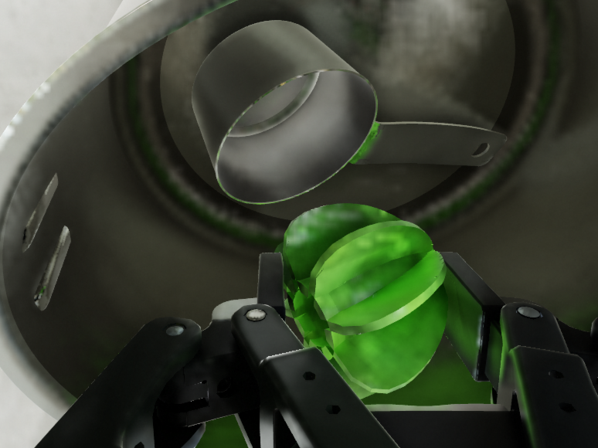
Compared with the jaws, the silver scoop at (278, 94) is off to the left.
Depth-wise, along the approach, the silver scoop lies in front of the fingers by 2.3 centimeters.
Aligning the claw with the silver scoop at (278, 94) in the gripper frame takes 2.5 centimeters left and 5.8 centimeters up.
